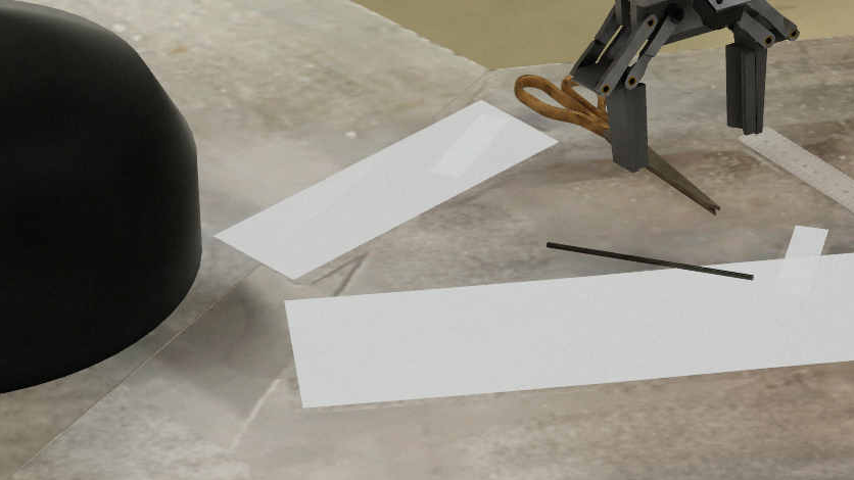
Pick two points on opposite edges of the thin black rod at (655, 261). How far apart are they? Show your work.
Real size ≈ 13.5 cm
Edge pixels: (546, 244), (753, 277)
Apparent size = √((753 - 546)² + (277 - 244)²) = 210 px
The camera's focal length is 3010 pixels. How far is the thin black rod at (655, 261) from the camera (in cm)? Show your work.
Distance from the camera = focal length × real size / apparent size = 3010 × 13.5 / 210 = 193.5 cm
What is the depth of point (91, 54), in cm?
186.7
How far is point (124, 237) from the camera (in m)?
1.786
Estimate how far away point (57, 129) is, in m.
1.790
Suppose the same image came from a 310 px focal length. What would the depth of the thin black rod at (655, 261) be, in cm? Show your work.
Distance from the camera = focal length × real size / apparent size = 310 × 13.5 / 210 = 19.9 cm
